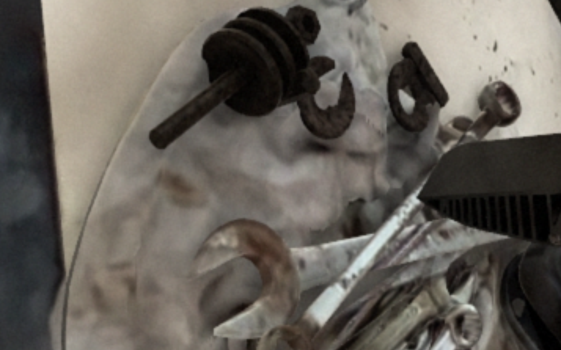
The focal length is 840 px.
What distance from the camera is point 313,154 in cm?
31.9

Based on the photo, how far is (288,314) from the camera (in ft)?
0.922

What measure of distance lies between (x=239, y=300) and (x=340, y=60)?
103mm

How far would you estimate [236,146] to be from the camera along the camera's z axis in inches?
11.45

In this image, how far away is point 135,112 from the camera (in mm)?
264

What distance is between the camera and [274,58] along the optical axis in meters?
0.277

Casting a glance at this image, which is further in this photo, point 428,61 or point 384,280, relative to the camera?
point 428,61

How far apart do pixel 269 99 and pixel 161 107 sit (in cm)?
3.5

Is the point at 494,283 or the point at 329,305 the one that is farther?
the point at 494,283

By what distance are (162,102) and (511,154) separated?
113mm

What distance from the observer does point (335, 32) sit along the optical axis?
332 mm

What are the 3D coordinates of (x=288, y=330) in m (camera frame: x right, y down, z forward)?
(0.003, 0.050, 0.270)

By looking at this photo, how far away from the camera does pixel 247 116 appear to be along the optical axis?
28.9 cm

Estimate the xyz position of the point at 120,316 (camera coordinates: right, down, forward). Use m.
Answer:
(-0.048, 0.042, 0.249)

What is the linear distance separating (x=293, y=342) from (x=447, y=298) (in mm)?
98

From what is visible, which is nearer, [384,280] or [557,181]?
[557,181]

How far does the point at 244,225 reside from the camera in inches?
11.11
